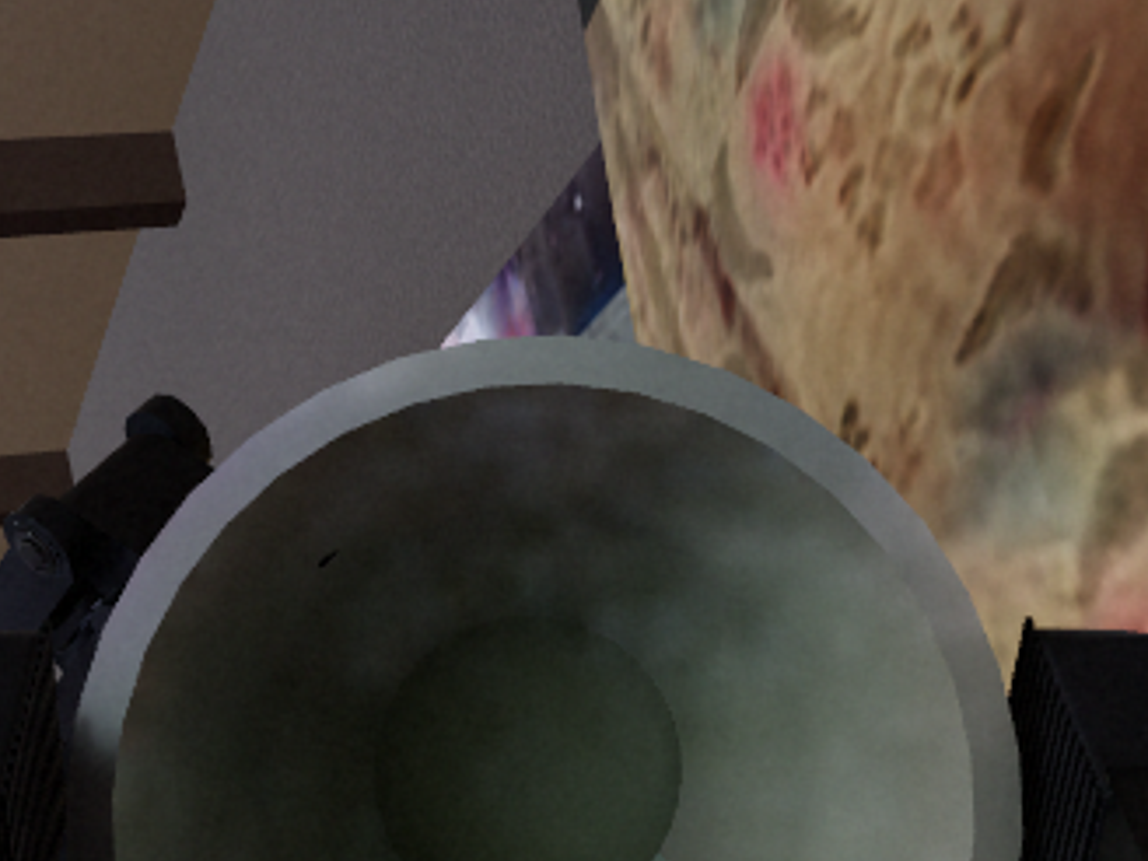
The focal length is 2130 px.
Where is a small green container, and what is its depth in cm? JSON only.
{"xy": [715, 663], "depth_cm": 15.9}
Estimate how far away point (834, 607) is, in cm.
14.6
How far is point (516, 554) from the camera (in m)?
0.160
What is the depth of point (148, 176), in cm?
201.0
